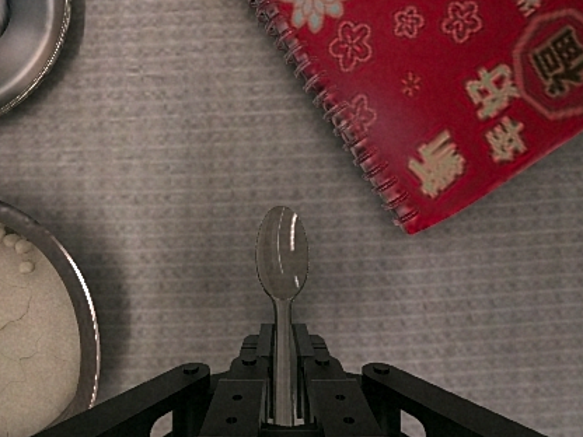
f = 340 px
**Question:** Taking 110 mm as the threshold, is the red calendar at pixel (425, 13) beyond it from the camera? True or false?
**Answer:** true

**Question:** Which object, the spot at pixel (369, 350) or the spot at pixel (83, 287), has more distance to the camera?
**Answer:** spot at pixel (369, 350)

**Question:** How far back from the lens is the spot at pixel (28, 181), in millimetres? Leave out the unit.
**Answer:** 177

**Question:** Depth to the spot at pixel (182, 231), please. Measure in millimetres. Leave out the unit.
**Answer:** 181

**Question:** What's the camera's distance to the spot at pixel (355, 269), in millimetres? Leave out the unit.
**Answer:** 184

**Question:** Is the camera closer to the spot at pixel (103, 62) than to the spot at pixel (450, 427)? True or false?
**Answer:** false

